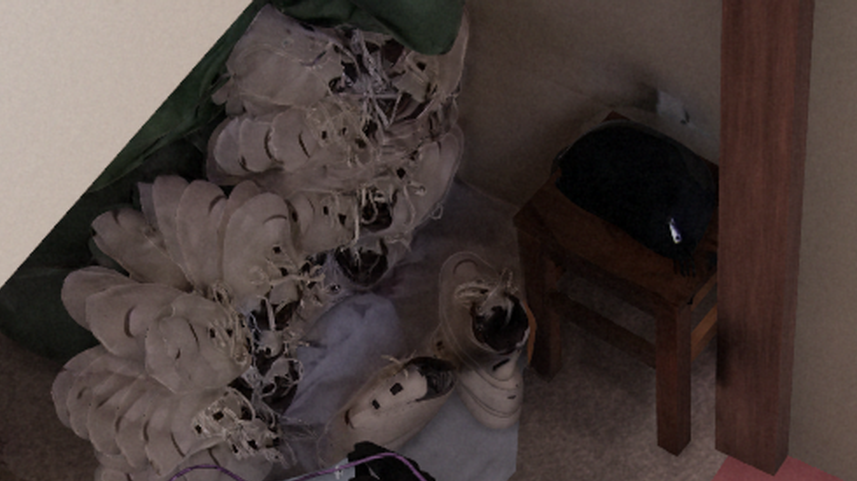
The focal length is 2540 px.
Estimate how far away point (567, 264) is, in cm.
409.9
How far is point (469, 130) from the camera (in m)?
4.505
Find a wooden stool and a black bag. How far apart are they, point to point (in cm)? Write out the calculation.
Wooden stool: at (544, 247), depth: about 410.4 cm
Black bag: at (641, 198), depth: about 403.4 cm
Offset in the image plane: about 16.7 cm
Depth offset = 410.4 - 403.4 = 7.0 cm
Total distance = sqrt(offset in the image plane^2 + depth offset^2) = sqrt(16.7^2 + 7.0^2) = 18.1 cm
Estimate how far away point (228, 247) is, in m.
4.132
